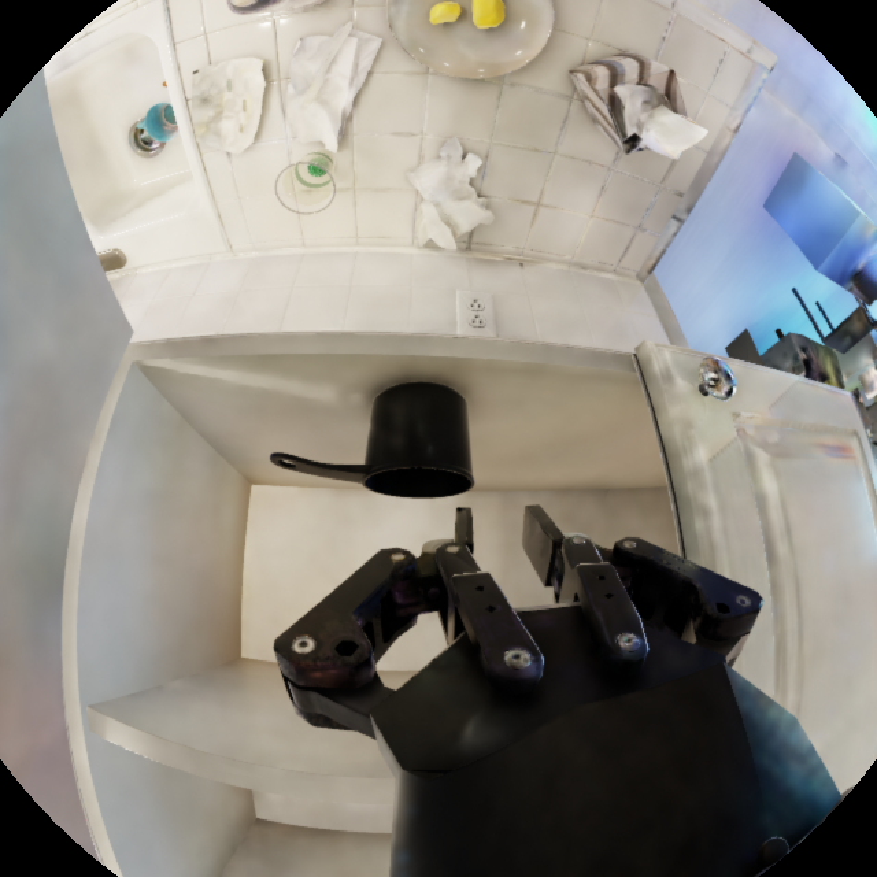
Prompt: how much do i slide the jaws over and up or down so they're lined up on the black measuring cup seen at (422, 462)
(Unit: meters)
Response: The in-plane displacement between the gripper axis and the black measuring cup seen at (422, 462) amounts to 0.035 metres left and 0.015 metres up.

Prompt: How far does the black measuring cup seen at (422, 462) lie from the point of view of this shot? (Unit: meters)
Response: The image puts the black measuring cup seen at (422, 462) at a depth of 0.216 metres.

Prompt: After going 0.03 metres forward, am I still short of the surface at (96, 321)? Yes or no?
Response: No

